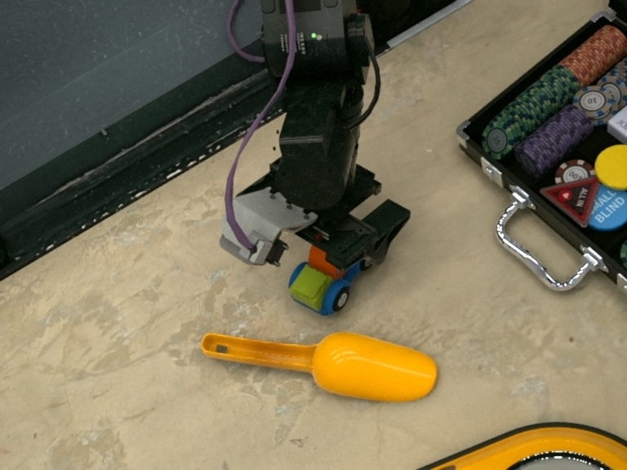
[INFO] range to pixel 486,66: 1.131 m.
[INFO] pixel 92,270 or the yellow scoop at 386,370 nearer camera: The yellow scoop at 386,370.
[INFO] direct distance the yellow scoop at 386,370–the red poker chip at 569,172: 0.269 m.
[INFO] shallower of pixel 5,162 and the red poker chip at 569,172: The red poker chip at 569,172.
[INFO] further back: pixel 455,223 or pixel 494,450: Pixel 455,223.
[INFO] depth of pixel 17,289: 1.138 m.
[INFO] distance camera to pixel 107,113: 1.220 m.
